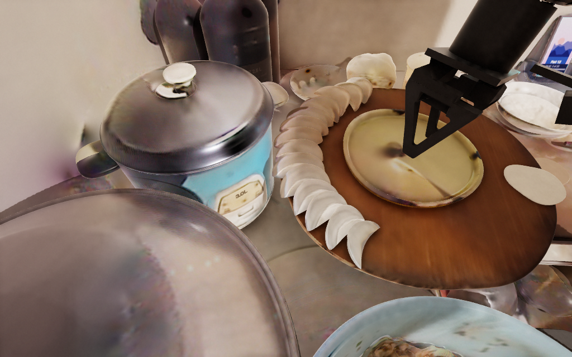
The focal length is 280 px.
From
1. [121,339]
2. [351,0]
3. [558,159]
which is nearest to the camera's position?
[121,339]

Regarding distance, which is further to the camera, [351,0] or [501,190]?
[351,0]

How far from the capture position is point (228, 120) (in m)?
0.36

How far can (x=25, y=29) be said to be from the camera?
0.36 metres

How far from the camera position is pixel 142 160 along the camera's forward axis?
343mm

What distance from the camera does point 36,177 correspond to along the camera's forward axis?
378 mm

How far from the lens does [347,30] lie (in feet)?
2.55

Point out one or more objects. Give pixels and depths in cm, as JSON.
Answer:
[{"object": "cooker", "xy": [172, 132], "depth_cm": 35.0}, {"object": "raw dumpling", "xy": [369, 227], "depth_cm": 34.8}]

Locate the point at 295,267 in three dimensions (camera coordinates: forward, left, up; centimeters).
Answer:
(46.8, -1.5, -14.8)

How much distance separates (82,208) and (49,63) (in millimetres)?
282

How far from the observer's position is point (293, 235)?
50.7cm

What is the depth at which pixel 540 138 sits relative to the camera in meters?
0.64

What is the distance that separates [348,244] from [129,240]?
232 mm

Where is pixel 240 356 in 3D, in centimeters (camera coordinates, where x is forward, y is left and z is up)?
(17.1, 2.8, -10.8)

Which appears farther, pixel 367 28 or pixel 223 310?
pixel 367 28

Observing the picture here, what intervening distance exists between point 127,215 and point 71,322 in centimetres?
9.3

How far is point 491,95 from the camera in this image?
0.26 m

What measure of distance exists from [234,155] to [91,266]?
20.9 centimetres
